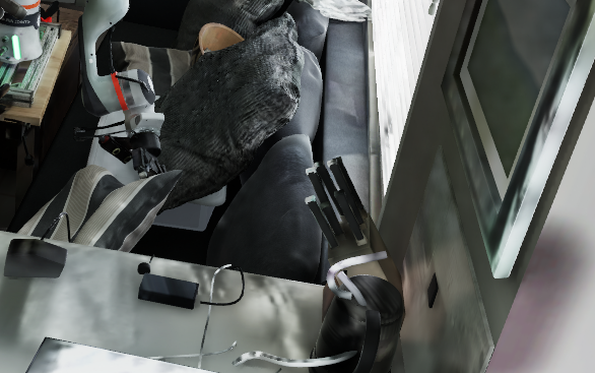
The depth of the kitchen knives at (357, 210) is 1.75 metres.
The estimated distance from the kitchen knives at (357, 210) to the black rectangular box at (147, 287) is 0.42 metres.
As the crow flies, the surface at (123, 172) to the surface at (352, 61) is 0.94 metres.
Measured from the camera, the farther of the black rectangular box at (147, 287) and the surface at (43, 131) is the surface at (43, 131).
The estimated distance from the surface at (43, 131) to the surface at (207, 180) is 1.21 metres.
The surface at (207, 180) appears at a camera distance of 2.64 metres.
Looking at the surface at (336, 128) and the surface at (80, 201), the camera sits closer to the surface at (80, 201).
